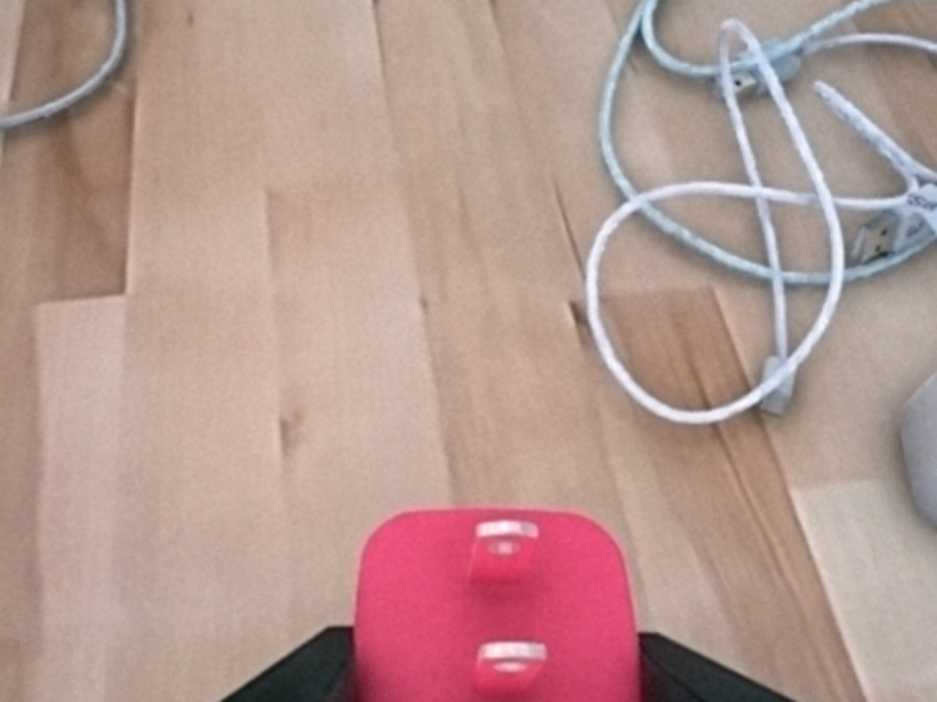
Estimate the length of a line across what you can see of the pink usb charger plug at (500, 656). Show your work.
True size: about 3.3 cm
Edges: (356, 656), (639, 656)
Size in pixels = 639 - 356 = 283 px
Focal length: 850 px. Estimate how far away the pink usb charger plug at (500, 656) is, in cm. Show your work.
Distance = focal length * true size / size in pixels = 850 * 3.3 / 283 = 9.9 cm
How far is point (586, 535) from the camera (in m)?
0.10
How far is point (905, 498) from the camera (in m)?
0.23
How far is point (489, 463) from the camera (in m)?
0.24
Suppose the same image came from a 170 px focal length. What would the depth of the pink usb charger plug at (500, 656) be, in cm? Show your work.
Distance = focal length * true size / size in pixels = 170 * 3.3 / 283 = 2.0 cm
